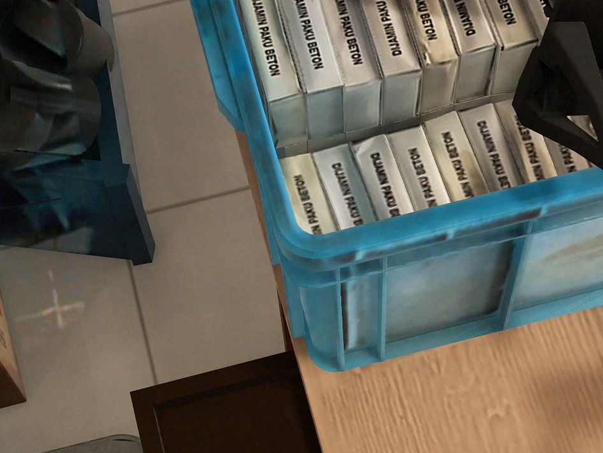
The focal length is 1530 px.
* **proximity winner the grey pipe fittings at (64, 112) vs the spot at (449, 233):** the spot at (449, 233)
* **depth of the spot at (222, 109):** 98 centimetres
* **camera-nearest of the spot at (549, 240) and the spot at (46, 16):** the spot at (549, 240)
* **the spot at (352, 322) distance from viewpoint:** 107 centimetres
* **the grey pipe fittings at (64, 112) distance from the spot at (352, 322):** 76 centimetres
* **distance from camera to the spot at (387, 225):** 91 centimetres
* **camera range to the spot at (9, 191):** 184 centimetres
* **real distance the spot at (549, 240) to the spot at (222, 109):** 24 centimetres
